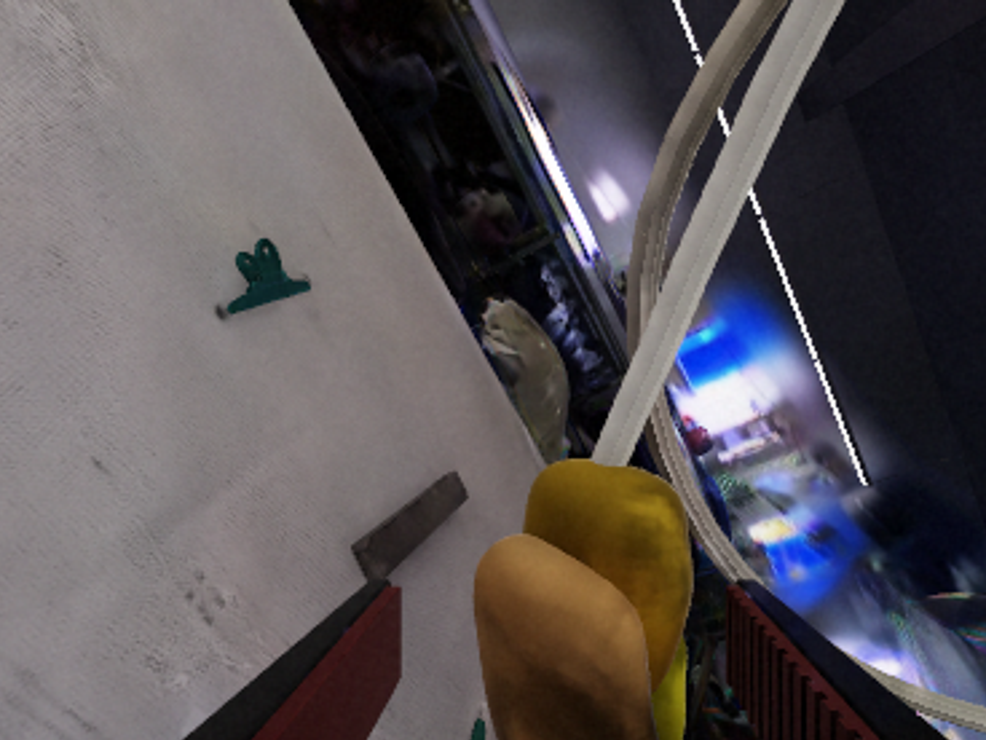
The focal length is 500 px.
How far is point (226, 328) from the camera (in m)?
0.502
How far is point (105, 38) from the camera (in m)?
0.512
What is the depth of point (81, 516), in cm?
33.5
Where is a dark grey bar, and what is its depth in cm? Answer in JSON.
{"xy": [405, 532], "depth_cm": 59.2}
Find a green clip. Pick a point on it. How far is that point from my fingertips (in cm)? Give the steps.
Where the fingertips would meet: pixel (562, 617), depth ≈ 12.0 cm
Green clip: pixel (261, 285), depth ≈ 54.9 cm
Ahead = object depth - fingertip depth = 54.9 - 12.0 = 42.9 cm
Right of the fingertips ≈ -33.0 cm
Down from the fingertips ≈ -16.6 cm
Total distance = √(ahead² + right² + down²) = √(42.9² + (-33.0)² + (-16.6)²) = 56.6 cm
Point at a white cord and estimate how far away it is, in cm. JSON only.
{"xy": [689, 269], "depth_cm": 10.5}
